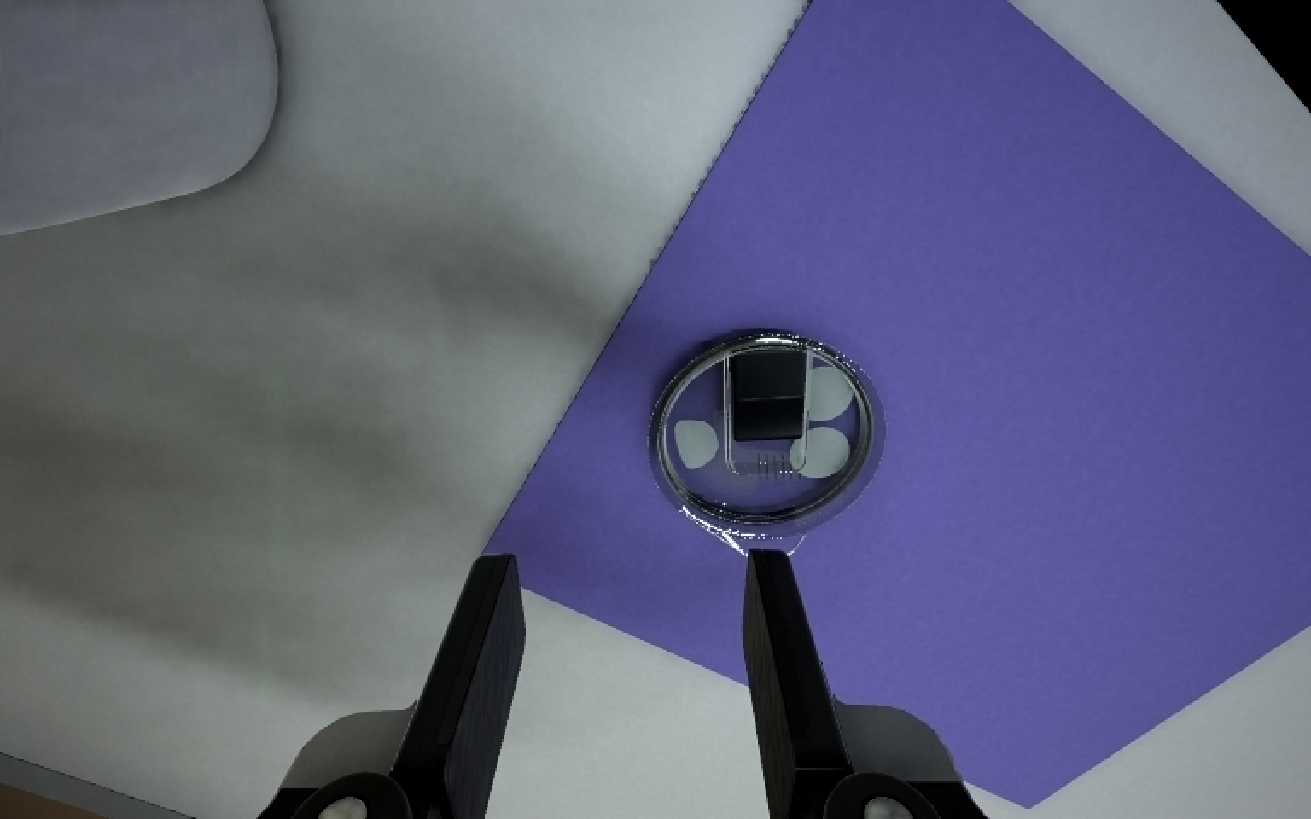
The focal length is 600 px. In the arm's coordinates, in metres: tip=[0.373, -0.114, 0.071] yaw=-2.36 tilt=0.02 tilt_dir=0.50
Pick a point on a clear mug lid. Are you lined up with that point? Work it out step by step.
Clear mug lid: pixel (787, 453)
Spot straight below the gripper: (649, 348)
Gap right in the picture ≈ 0.052 m
Gap up in the picture ≈ -0.040 m
Picture right, in the arm's axes = (cos(yaw), sin(yaw)) = (cos(-2.36), sin(-2.36)) = (-0.710, -0.704)
Picture up, in the arm's axes = (-sin(yaw), cos(yaw)) = (0.704, -0.710)
Move = gap right × picture right + gap up × picture up = 0.052 × (-0.710, -0.704) + (-0.040) × (0.704, -0.710) = (-0.065, -0.008) m
New position = tip + move = (0.373, -0.114) + (-0.065, -0.008) = (0.308, -0.122) m
Length of the move = √((-0.065)² + (-0.008)²) = 0.065 m
Lined up (within 0.02 m)? 0.065 ≥ 0.02, so no
